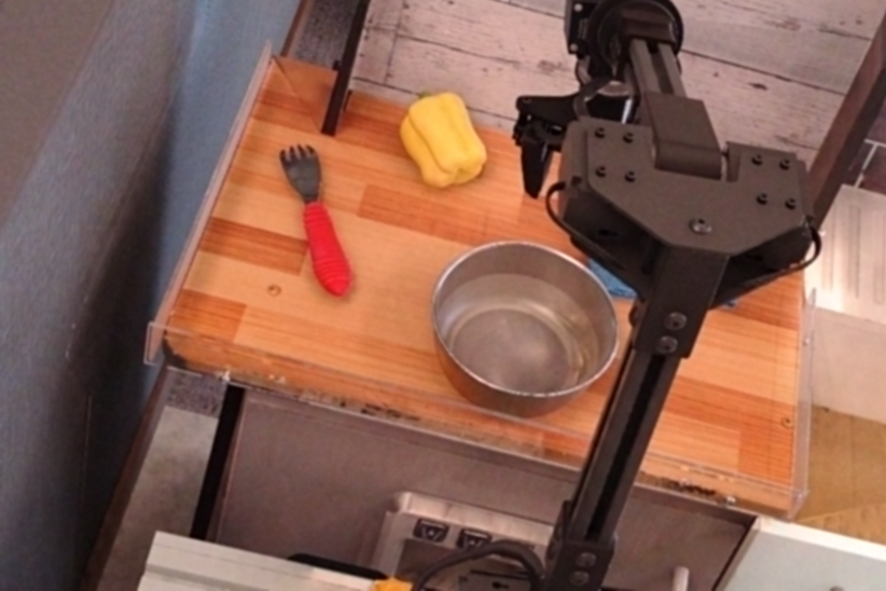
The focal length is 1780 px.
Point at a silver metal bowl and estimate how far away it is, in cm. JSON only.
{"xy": [520, 307], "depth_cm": 116.4}
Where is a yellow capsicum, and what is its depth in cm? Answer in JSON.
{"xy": [433, 122], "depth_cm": 121.2}
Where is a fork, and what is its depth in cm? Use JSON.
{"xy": [327, 273], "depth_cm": 113.7}
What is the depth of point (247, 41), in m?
1.656
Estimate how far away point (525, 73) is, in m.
1.236
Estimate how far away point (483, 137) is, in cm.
126.9
